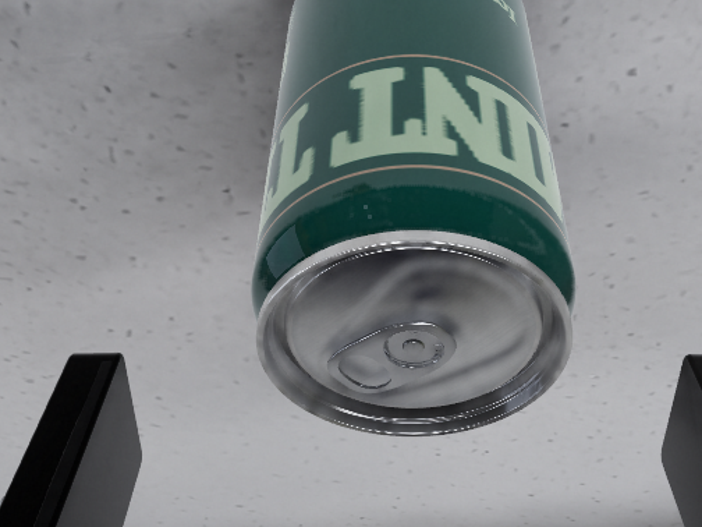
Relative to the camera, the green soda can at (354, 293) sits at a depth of 5.7 inches.
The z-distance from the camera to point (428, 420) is 6.7 inches.
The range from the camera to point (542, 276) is 5.4 inches.
